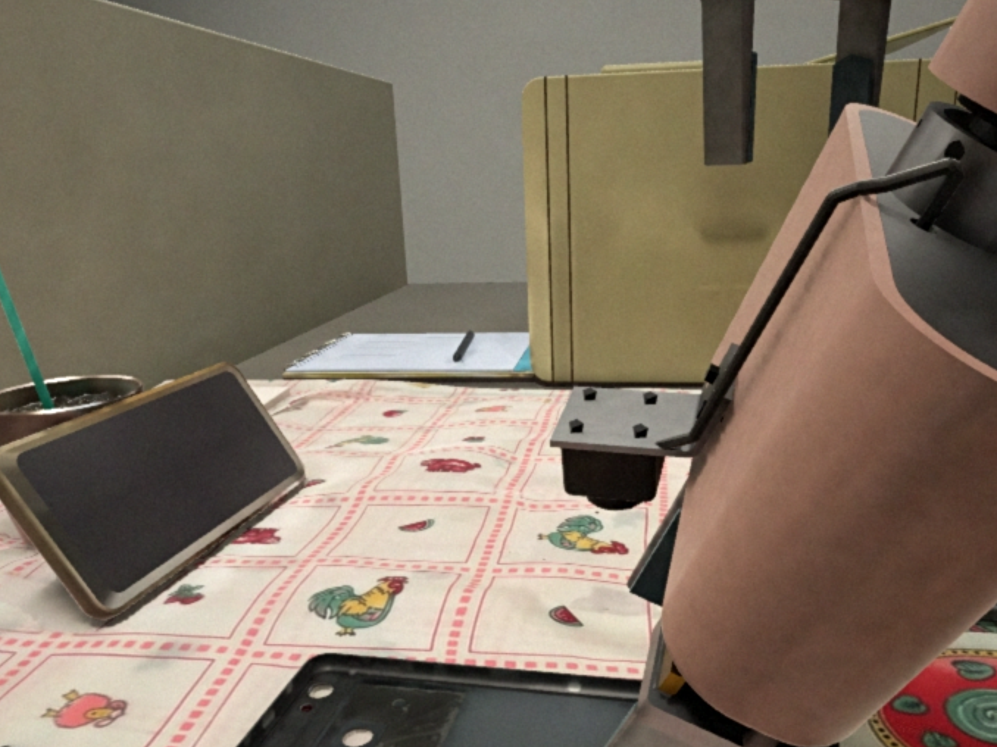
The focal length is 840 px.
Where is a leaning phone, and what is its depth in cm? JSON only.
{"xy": [203, 431], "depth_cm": 46.0}
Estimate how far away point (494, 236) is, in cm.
216.7
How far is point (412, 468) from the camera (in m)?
0.519
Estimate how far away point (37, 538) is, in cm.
35.0
